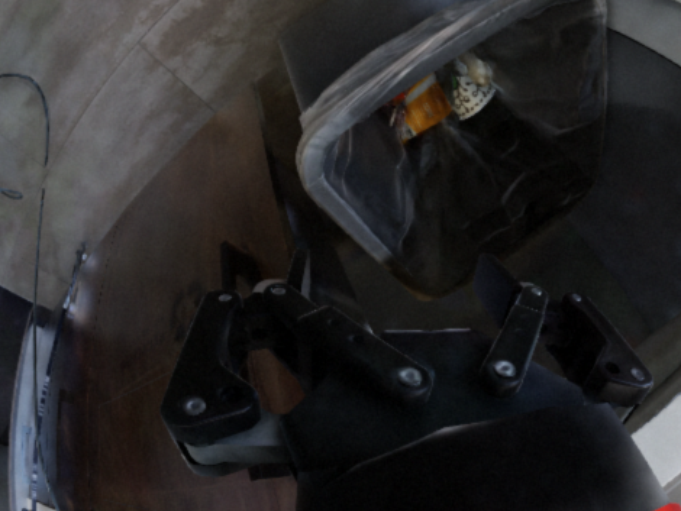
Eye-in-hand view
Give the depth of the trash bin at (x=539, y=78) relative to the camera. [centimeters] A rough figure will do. 34
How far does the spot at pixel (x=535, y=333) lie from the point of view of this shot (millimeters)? 85
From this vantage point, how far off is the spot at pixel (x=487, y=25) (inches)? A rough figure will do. 8
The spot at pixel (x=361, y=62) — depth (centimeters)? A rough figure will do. 27
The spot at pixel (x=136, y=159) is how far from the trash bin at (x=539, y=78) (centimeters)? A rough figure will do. 91
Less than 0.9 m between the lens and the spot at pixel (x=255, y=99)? yes
